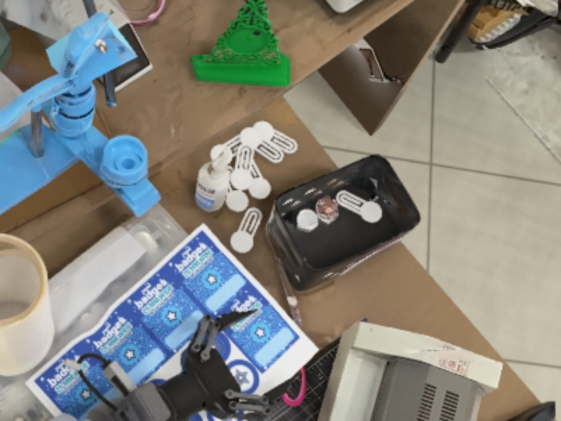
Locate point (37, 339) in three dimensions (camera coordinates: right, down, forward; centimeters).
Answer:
(-26.5, 14.0, 113.0)

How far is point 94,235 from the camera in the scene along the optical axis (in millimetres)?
1370

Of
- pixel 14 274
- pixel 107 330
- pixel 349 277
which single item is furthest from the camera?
pixel 349 277

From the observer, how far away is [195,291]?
130.4 centimetres

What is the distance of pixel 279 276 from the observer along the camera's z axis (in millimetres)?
1400

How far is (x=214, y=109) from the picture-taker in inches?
57.09

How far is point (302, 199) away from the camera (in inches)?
55.54

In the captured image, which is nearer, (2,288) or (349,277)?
(2,288)

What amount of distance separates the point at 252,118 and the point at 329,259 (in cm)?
23.1

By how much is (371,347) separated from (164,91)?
0.456 m

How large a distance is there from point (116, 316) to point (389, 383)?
346mm

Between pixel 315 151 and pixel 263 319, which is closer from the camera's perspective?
pixel 263 319

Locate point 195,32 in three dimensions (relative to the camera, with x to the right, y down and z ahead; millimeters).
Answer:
(-120, -250, 1489)

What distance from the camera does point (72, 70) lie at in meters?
1.089

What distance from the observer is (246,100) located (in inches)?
57.70

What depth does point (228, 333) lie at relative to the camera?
4.240ft

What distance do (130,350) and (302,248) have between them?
28.9 centimetres
